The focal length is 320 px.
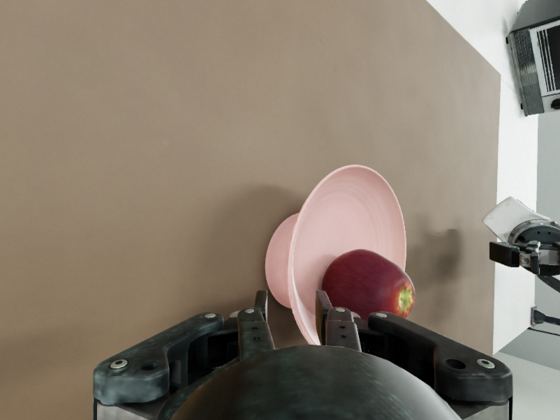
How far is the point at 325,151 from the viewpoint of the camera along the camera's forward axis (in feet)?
1.413

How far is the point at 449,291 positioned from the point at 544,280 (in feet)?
0.555

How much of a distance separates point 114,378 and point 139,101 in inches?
9.30

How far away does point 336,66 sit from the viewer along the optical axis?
43.9 cm

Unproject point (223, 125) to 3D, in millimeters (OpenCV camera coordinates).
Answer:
(-58, -88, 328)

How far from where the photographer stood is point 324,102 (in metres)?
0.426

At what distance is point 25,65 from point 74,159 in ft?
0.230

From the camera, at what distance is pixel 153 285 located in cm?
28.9

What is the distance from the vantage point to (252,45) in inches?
13.68

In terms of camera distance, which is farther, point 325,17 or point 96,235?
point 325,17

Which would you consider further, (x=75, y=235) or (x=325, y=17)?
(x=325, y=17)

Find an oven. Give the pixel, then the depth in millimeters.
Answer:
[547, 69], 922 millimeters

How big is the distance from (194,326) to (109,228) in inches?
6.53

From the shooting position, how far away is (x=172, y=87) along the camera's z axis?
0.292 metres

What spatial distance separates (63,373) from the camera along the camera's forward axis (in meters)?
0.249

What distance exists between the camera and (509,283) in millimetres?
995

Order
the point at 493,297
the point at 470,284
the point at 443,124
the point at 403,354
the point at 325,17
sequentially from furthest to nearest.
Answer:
the point at 493,297
the point at 470,284
the point at 443,124
the point at 325,17
the point at 403,354

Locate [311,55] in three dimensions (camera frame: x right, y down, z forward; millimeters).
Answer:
(40, -200, 407)
